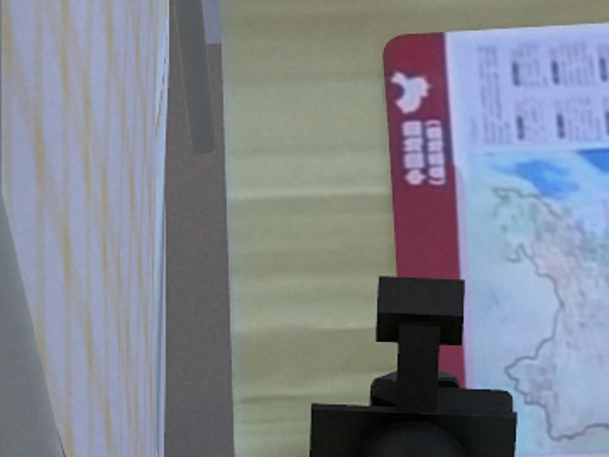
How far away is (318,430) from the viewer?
5.172 ft

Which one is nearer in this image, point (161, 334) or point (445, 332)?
point (445, 332)

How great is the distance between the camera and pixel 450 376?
62.93 inches

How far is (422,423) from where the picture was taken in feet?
5.148

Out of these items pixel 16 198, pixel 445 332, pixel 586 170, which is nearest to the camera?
pixel 16 198

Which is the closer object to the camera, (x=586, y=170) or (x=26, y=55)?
(x=26, y=55)

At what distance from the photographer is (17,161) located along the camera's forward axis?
835 mm

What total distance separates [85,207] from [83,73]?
47 mm

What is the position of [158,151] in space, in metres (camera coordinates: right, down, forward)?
(-0.076, -0.040, 1.651)

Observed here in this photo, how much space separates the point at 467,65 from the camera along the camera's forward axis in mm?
1763

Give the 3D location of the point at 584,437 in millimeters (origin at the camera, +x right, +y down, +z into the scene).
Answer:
(146, 109, 1660)

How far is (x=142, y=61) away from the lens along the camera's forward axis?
129.9cm

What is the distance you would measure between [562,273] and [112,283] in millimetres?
621

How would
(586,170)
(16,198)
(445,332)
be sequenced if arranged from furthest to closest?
(586,170)
(445,332)
(16,198)

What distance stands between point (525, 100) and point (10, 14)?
93.2 cm

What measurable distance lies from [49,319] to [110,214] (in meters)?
0.237

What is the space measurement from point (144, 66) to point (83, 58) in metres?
0.277

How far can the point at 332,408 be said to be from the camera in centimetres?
157.2

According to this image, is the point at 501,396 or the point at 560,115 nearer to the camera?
the point at 501,396

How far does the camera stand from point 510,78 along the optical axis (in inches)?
69.25

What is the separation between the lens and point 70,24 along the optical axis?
3.270 feet

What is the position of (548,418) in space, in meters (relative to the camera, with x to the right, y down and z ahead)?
(0.128, 0.100, 1.666)

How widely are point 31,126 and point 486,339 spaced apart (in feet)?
2.752
